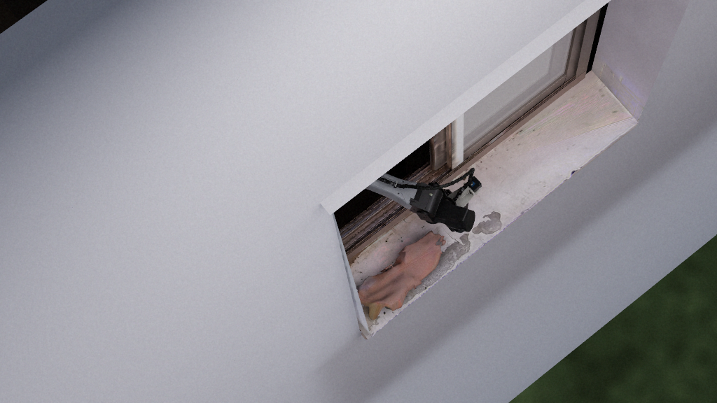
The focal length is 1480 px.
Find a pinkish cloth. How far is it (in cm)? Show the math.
Position in the image: (419, 259)
Edge pixels: (366, 306), (445, 242)
Span in the image = sqrt((445 - 366)**2 + (306 - 242)**2) = 102 px
True span ~ 27.7 cm
Distance from the camera = focal length * true span / span in the image = 1480 * 27.7 / 102 = 401.9 cm
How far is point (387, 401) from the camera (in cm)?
514.1
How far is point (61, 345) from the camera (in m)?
2.49
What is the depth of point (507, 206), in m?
4.01
